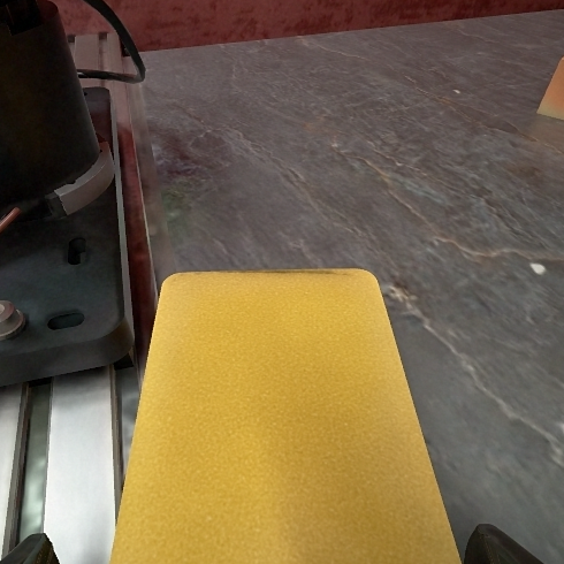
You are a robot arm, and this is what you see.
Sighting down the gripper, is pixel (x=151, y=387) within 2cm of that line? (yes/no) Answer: No
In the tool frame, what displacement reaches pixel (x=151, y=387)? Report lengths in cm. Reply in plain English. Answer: In gripper coordinates, the offset from the fingertips to pixel (x=151, y=387) is 2.9cm left, 2.3cm up and 3.1cm forward.
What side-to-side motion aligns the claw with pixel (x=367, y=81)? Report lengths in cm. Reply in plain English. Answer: Relative to the jaws, the side-to-side position of pixel (x=367, y=81) is 8.2cm right.
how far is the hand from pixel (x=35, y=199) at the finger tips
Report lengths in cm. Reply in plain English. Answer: The gap between the jaw tips and pixel (x=35, y=199) is about 14.6cm.
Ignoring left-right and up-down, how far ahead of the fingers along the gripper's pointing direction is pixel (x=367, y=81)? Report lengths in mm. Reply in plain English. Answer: In the gripper's forward direction, the gap from the tips to pixel (x=367, y=81) measures 305mm.
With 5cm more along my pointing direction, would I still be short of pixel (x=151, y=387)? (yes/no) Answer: No
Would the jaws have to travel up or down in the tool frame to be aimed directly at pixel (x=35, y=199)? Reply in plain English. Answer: In gripper coordinates, pointing straight at pixel (x=35, y=199) requires the gripper to move up.
